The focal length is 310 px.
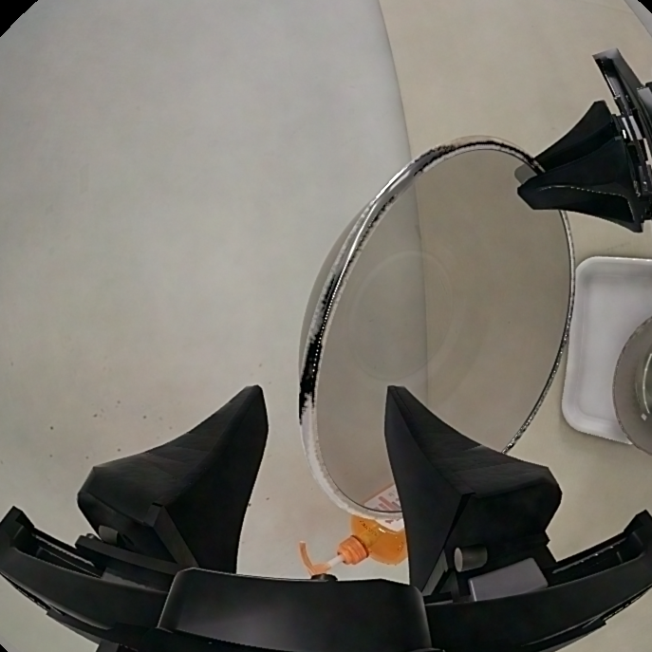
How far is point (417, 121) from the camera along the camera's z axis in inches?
14.93

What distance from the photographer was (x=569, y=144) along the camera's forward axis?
0.104 m

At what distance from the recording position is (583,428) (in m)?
0.255

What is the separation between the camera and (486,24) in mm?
234

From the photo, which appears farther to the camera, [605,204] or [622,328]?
[622,328]

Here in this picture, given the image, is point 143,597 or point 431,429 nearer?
point 143,597

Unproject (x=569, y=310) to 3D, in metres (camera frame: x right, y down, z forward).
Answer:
(0.182, -0.014, 0.184)

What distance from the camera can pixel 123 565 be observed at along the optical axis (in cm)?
3.4

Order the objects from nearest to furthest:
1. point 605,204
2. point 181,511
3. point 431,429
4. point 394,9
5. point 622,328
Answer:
point 181,511, point 431,429, point 605,204, point 622,328, point 394,9

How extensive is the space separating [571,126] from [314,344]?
0.364 metres

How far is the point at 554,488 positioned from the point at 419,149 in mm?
462

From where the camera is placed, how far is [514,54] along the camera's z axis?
22.7cm

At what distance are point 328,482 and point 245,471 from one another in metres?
0.047

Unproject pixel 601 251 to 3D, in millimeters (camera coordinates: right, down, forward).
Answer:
(280, -82, 227)

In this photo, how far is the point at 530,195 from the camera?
13.8cm

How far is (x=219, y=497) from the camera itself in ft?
0.206

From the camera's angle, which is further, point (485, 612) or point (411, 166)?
point (411, 166)

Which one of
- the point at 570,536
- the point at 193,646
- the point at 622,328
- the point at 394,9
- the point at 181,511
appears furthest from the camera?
the point at 394,9

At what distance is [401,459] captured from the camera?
81 millimetres

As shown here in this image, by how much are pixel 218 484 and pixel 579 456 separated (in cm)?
40.9

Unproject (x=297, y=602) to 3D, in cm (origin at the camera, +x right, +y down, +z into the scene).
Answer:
(-0.2, 1.9, 1.6)

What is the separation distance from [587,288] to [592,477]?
0.232 metres

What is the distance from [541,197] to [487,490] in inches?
6.52
